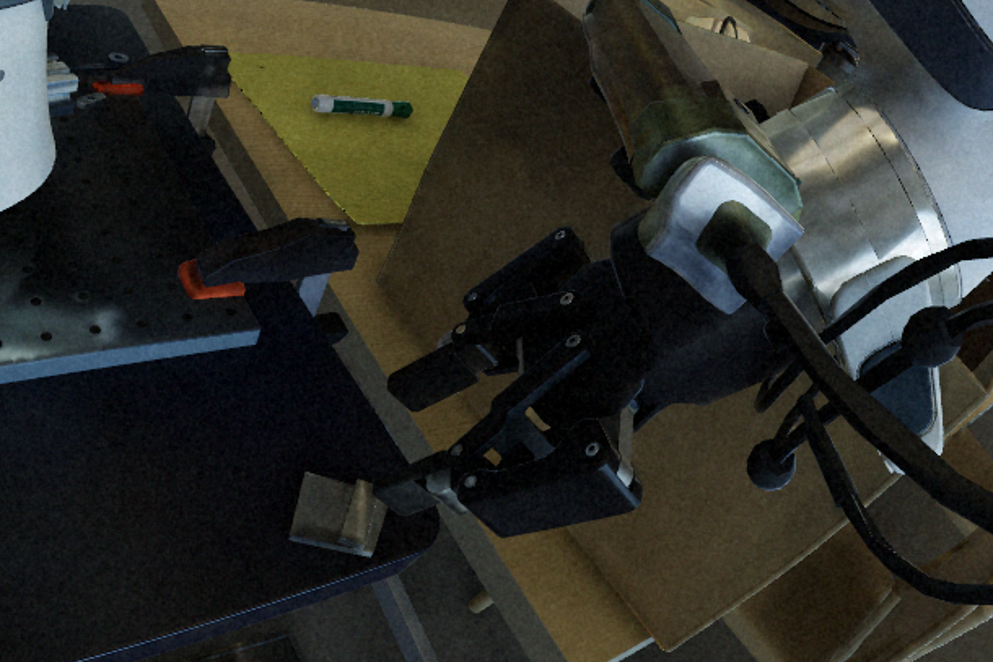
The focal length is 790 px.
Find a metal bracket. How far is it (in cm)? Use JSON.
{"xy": [319, 513], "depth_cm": 36.0}
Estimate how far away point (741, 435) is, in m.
0.40
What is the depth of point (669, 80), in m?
0.18
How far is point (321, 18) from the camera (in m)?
0.98
